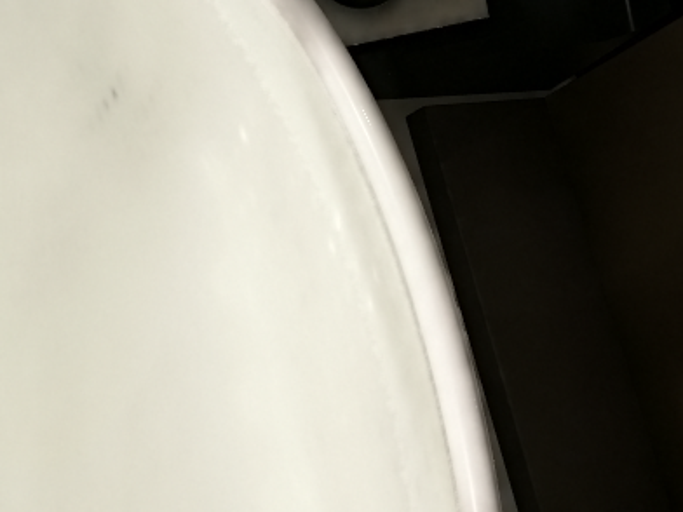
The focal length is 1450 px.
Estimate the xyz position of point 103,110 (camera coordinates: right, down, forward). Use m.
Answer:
(-0.041, -0.025, 0.246)

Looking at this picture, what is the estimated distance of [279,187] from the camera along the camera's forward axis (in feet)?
0.668

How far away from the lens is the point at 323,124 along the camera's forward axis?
0.180m

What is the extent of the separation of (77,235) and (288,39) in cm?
10.1

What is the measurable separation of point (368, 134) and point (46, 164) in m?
0.122

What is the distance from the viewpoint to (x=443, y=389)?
0.150 metres

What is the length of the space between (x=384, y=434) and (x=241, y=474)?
0.153 ft

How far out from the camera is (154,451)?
252 mm

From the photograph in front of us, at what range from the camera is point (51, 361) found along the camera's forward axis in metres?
0.279

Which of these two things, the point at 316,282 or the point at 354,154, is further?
the point at 316,282

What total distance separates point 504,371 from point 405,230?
2.396 feet

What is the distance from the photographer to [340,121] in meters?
0.165

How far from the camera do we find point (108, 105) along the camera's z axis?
24.4 centimetres

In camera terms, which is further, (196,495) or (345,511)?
(196,495)

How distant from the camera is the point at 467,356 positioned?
0.497ft

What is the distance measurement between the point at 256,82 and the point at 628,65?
0.734m

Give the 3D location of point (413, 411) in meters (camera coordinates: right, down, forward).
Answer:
(0.009, 0.019, 0.176)

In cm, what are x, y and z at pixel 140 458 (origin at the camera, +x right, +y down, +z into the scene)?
(-3.6, 3.6, 25.7)

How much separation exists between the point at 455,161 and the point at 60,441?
64.5 cm

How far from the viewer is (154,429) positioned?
0.824 feet

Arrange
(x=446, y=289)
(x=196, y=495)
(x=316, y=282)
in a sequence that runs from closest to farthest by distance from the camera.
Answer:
(x=446, y=289) → (x=316, y=282) → (x=196, y=495)

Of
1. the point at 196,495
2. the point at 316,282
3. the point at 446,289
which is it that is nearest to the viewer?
the point at 446,289

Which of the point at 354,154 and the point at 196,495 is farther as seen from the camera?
the point at 196,495
